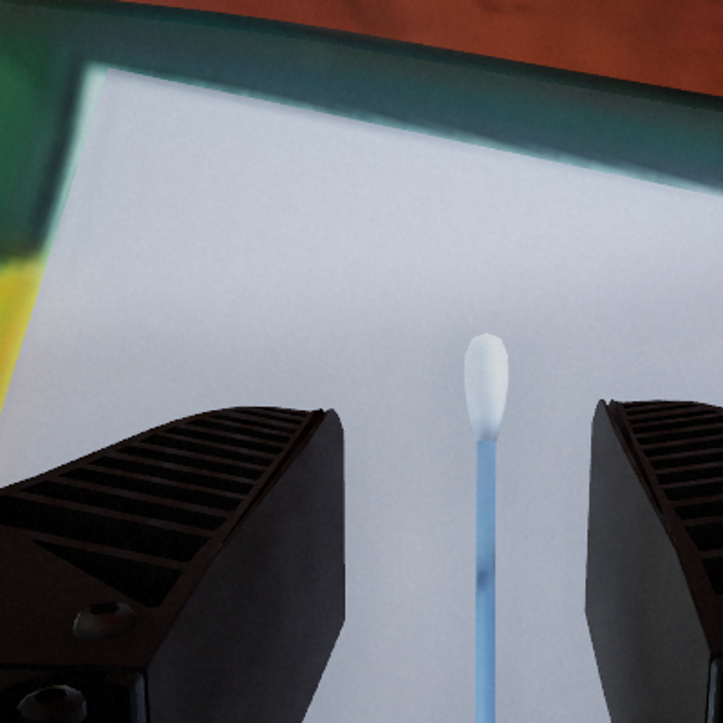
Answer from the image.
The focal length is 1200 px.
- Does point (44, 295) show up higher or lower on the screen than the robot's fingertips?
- In the photo, point (44, 295) appears higher than the robot's fingertips.
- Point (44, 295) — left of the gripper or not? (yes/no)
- yes
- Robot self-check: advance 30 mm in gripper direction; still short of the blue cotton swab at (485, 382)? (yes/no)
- no
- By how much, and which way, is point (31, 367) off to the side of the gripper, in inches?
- 2.3 in to the left, roughly.
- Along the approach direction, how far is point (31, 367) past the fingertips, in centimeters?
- That'd be 2.7 cm.
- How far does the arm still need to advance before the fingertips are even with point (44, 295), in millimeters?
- Estimated 31 mm.
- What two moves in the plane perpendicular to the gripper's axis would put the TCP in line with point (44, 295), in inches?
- Go 2.2 in to the left and 0.7 in up.
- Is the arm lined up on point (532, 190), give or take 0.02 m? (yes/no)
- no
